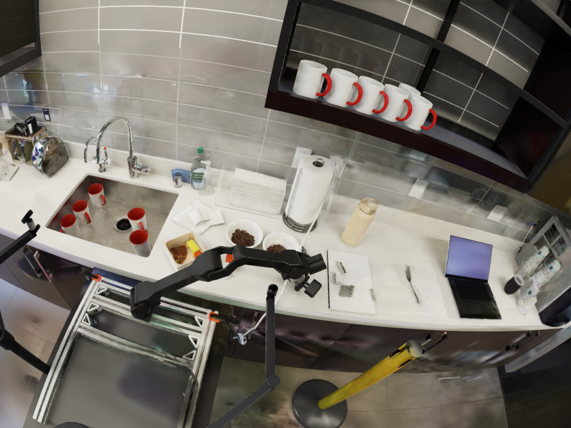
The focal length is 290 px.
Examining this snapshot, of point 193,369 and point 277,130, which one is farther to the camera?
point 277,130

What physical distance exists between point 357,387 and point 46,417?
1.214 metres

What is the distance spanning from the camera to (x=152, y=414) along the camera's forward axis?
0.687 metres

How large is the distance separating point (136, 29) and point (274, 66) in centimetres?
69.3

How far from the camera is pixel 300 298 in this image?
1084 millimetres

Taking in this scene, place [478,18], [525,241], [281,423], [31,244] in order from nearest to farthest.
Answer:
[478,18] < [31,244] < [281,423] < [525,241]

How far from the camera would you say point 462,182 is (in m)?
1.307

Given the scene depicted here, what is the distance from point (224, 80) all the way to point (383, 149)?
0.743 metres

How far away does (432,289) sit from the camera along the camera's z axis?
4.098 feet

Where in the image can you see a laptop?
[475,302]

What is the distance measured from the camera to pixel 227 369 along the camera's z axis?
1577 millimetres

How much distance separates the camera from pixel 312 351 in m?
1.374

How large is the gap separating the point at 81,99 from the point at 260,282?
4.024 ft

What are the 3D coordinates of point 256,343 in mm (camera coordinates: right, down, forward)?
(-143, 644, 1349)

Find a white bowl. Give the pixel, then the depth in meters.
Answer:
(234, 225), 1.218 meters

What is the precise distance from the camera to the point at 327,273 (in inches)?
47.14

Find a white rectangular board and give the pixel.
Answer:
[356, 279]

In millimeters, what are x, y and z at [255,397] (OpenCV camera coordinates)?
(-64, 396, 542)

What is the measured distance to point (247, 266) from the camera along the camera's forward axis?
1136 mm

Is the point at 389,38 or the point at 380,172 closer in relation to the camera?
the point at 389,38
